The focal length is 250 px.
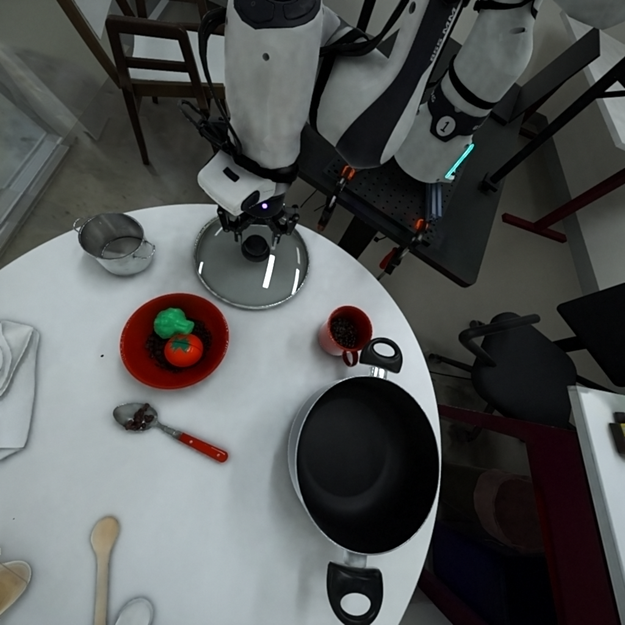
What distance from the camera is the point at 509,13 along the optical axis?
0.375 m

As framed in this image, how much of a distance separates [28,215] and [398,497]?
1.817 m

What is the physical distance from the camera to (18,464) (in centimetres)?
36.3

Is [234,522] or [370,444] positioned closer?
[234,522]

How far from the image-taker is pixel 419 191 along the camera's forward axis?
0.646 m

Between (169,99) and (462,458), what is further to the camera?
(169,99)

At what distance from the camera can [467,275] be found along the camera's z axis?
60.1 cm

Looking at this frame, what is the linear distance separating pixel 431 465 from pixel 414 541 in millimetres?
168

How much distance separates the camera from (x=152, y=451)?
407mm

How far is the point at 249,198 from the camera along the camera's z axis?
12.32 inches

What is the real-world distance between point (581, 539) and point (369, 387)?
2.347 ft

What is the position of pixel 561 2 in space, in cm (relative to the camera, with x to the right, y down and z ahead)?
(33.0, -41.2, 33.5)

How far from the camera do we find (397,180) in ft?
2.098

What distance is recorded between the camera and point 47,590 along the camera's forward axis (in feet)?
1.090

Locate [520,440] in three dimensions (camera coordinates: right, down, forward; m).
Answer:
(1.196, 0.734, 1.445)

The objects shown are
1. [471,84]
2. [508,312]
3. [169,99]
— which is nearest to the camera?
[471,84]

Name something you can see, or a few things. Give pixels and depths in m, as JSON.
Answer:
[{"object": "dark brown chair", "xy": [160, 57], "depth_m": 1.178}, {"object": "wooden spoon", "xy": [104, 527], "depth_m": 0.362}, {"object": "black pot", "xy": [392, 453], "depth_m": 0.497}, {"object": "red bowl", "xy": [145, 374], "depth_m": 0.403}, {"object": "steel pot", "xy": [110, 248], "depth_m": 0.490}]

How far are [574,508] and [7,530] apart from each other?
1.165 metres
